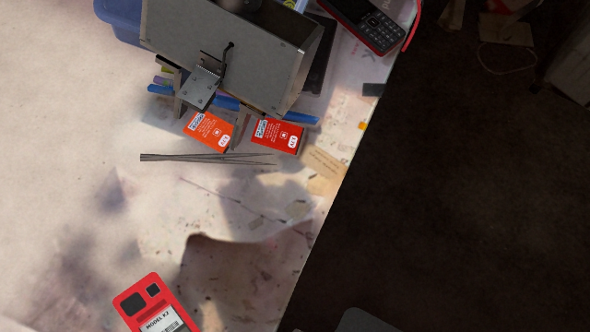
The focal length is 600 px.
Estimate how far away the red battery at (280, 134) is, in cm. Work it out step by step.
True span: about 5.2 cm
Endpoints: (254, 127), (300, 141)
Span in pixels = sqrt((300 - 254)^2 + (141 - 127)^2) = 48 px
Distance = focal length * true span / span in pixels = 600 * 5.2 / 48 = 65.0 cm
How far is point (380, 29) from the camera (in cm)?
72.3
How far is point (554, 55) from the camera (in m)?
1.618
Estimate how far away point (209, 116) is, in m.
0.643
